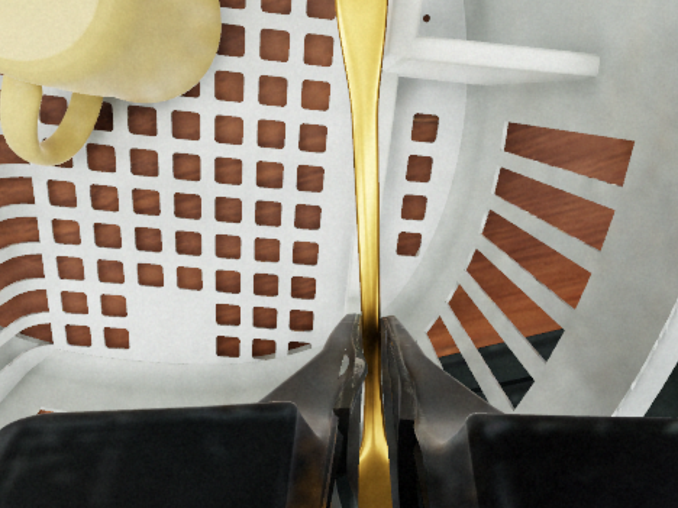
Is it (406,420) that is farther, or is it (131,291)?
(131,291)

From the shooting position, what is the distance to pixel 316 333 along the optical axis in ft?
0.997

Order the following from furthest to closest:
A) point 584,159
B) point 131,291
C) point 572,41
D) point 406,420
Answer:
1. point 131,291
2. point 584,159
3. point 572,41
4. point 406,420

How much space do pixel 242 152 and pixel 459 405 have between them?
8.59 inches

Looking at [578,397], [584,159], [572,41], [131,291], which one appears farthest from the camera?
[131,291]

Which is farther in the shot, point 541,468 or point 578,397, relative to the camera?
point 578,397

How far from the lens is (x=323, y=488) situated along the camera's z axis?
0.186ft

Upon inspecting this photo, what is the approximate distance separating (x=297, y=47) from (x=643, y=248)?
18.9cm

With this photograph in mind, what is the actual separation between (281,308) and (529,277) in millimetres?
154

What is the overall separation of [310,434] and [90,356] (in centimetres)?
31.0

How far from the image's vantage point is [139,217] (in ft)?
0.922

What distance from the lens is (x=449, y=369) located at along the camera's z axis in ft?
1.048

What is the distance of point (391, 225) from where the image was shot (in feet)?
0.925

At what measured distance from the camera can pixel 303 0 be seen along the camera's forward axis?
24.7 centimetres

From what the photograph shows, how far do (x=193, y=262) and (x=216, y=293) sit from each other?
0.022m

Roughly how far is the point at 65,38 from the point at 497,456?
0.583 feet

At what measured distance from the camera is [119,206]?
27.9cm

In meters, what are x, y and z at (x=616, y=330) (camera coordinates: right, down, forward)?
(0.085, 0.024, 0.145)

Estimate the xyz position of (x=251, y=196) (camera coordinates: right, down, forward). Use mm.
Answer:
(-48, -32, 277)

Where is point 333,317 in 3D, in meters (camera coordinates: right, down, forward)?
(-0.003, 0.039, 0.300)

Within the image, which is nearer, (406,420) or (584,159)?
(406,420)

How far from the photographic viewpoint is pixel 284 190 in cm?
27.6

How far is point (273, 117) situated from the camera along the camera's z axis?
0.264 metres
